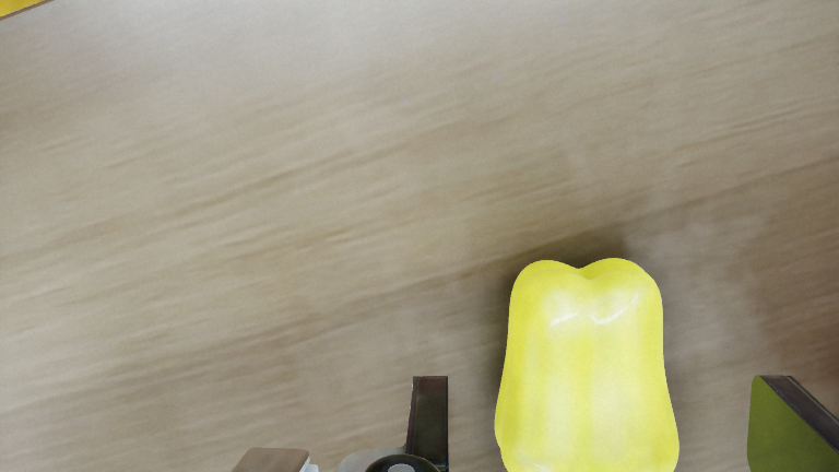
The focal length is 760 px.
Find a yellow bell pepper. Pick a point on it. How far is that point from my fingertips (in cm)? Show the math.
Where the fingertips would meet: pixel (591, 404), depth ~ 16.6 cm
Yellow bell pepper: pixel (577, 341), depth ~ 17.9 cm
Ahead = object depth - fingertip depth = 17.9 - 16.6 = 1.3 cm
Right of the fingertips ~ -0.1 cm
Down from the fingertips ~ -1.2 cm
Straight-line distance = sqrt(ahead**2 + right**2 + down**2) = sqrt(1.3**2 + (-0.1)**2 + (-1.2)**2) = 1.8 cm
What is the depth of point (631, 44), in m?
0.202
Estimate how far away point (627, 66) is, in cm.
20.3
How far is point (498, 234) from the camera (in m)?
0.213
